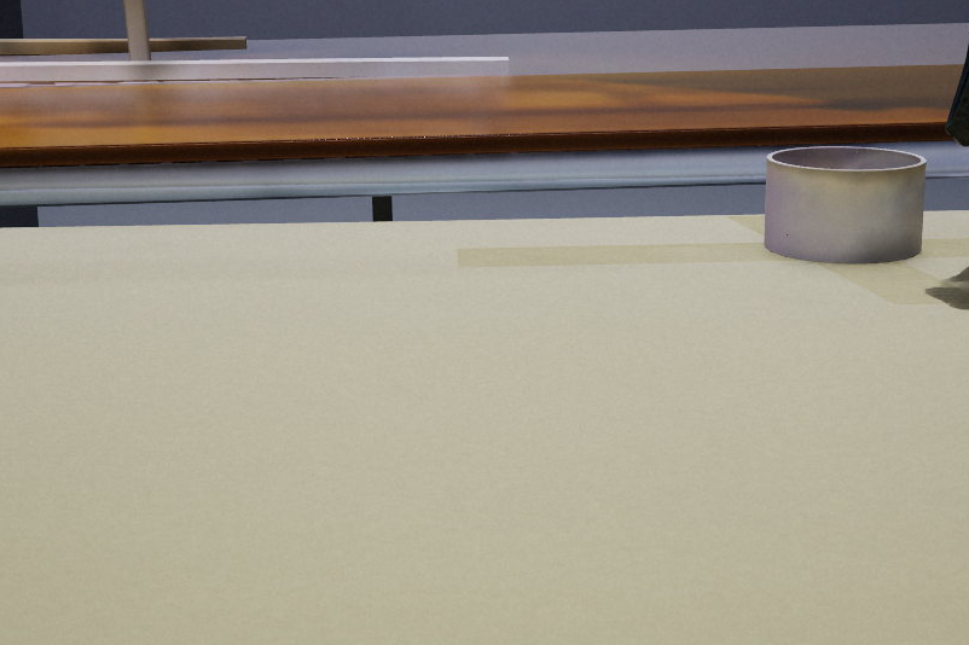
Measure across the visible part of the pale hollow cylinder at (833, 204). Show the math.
Real size ≈ 8.1 cm
Edges: (765, 202), (924, 207)
Size in pixels = sqrt((924 - 765)^2 + (207 - 202)^2) = 159 px
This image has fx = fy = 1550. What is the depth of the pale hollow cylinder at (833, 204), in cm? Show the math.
Distance from the camera = focal length * real size / size in pixels = 1550 * 8.1 / 159 = 79.0 cm
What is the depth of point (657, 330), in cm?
67.0
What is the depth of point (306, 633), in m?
0.391
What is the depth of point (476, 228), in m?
0.889
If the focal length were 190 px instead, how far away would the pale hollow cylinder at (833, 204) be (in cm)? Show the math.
Distance from the camera = focal length * real size / size in pixels = 190 * 8.1 / 159 = 9.7 cm
